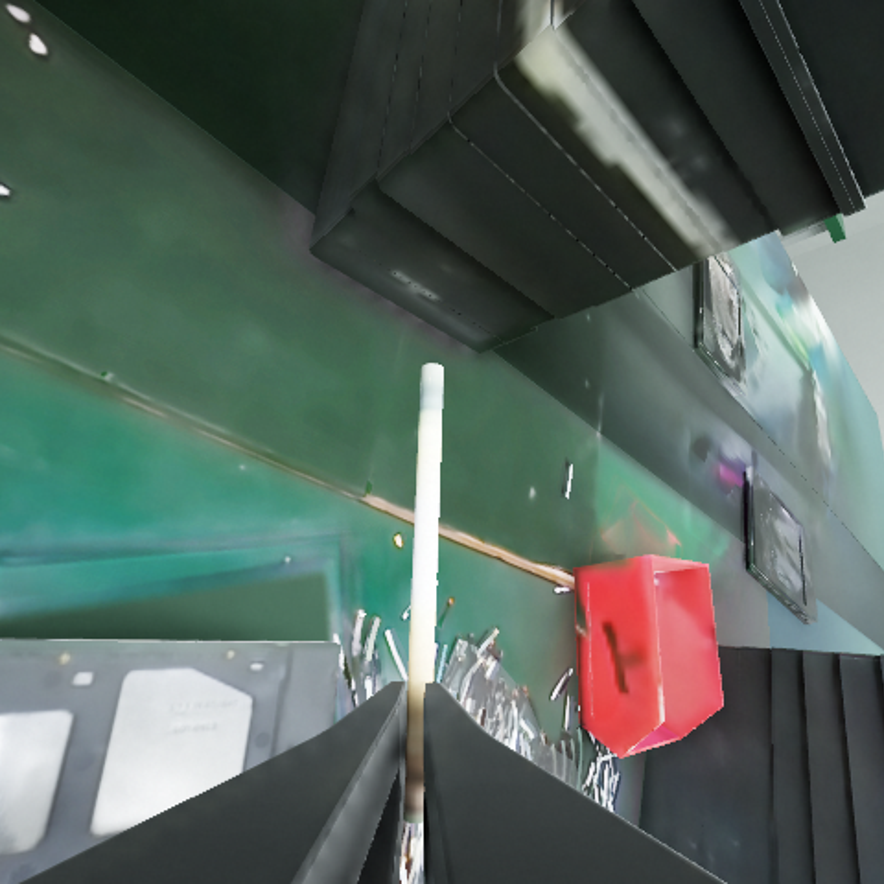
the red bin at (634, 619) separation from fingertips: 33.0 centimeters
the dark grey slab at (881, 835) lateral displacement from the jaws: Right by 27.9 centimeters
the dark grey slab at (881, 835) up/down from approach axis (gripper frame): Down by 21.8 centimeters
forward gap from the gripper tips along the gripper's pointing direction to the dark grey slab at (881, 835): 20.5 centimeters
